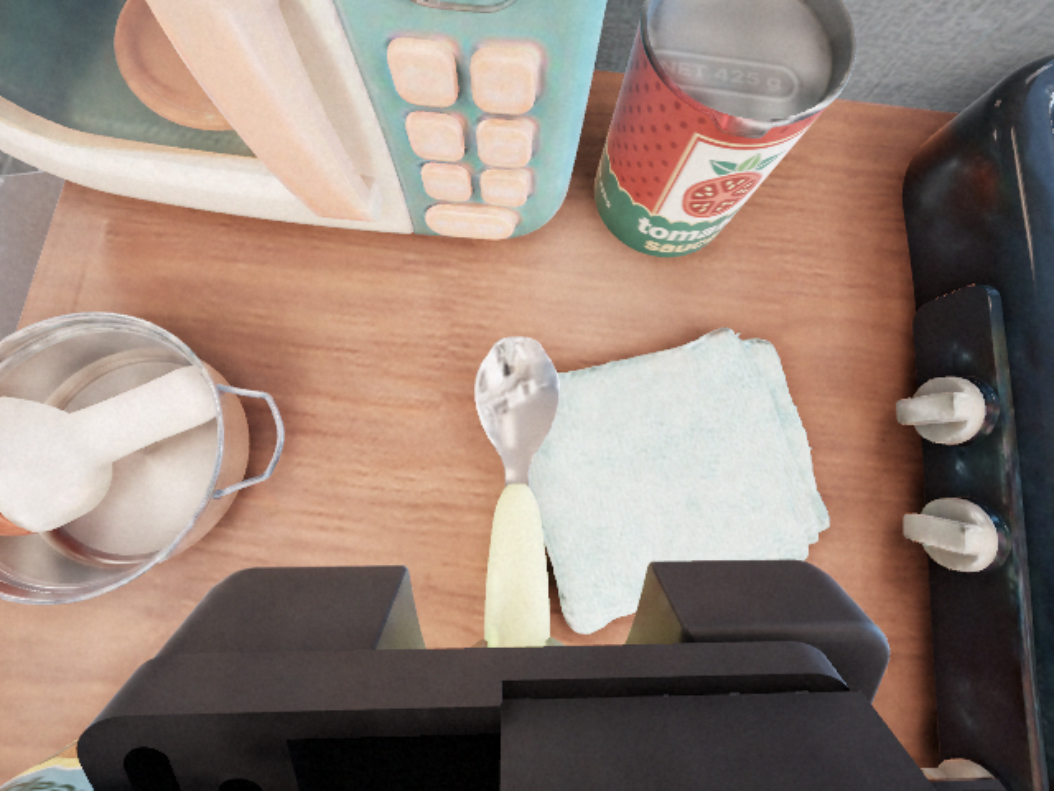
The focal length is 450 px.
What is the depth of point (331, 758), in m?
0.038
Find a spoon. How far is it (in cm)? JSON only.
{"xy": [521, 566], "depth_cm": 14.4}
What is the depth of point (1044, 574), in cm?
15.1
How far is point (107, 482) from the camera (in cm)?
17.2
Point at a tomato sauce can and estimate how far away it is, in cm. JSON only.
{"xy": [694, 102], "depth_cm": 13.1}
